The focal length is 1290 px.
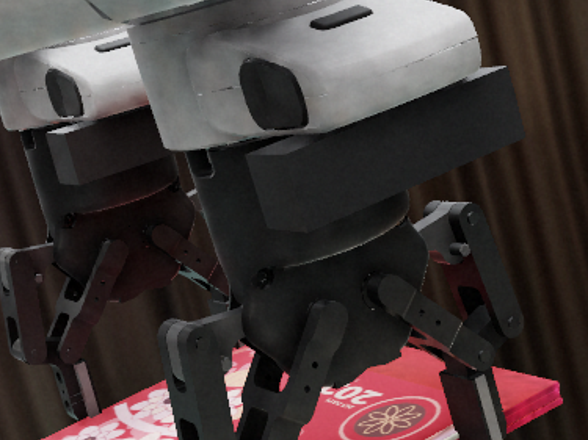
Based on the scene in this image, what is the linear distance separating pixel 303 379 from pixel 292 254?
0.159 feet

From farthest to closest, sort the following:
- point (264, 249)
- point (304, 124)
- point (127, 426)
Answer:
point (127, 426), point (264, 249), point (304, 124)

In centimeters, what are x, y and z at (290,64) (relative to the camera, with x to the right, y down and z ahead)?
(-0.1, -4.7, 39.1)

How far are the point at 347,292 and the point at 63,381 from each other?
0.247 metres

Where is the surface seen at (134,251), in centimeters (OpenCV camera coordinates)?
(-8.5, 1.7, 68.4)

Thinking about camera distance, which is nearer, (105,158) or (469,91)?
(469,91)

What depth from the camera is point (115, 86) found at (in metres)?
0.591

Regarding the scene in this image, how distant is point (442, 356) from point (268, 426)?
0.093 meters

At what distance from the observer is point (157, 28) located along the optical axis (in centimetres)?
43.4

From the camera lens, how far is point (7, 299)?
2.172ft

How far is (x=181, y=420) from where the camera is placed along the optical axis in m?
0.466

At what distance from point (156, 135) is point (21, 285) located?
0.360ft

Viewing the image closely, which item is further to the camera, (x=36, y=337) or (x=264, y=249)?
(x=36, y=337)

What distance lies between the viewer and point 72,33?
1.233 feet

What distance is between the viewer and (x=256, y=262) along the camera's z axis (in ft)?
1.488

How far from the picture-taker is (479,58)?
1.350 feet

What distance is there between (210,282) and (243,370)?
5.5 centimetres

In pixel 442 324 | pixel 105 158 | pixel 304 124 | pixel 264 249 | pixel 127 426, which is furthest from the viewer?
pixel 127 426

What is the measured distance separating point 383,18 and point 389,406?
0.732 ft

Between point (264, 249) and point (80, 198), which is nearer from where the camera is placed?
point (264, 249)

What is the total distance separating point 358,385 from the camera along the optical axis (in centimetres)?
61.4

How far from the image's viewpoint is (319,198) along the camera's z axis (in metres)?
0.392

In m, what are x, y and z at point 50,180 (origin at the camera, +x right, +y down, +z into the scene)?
(-0.123, -0.020, 0.655)
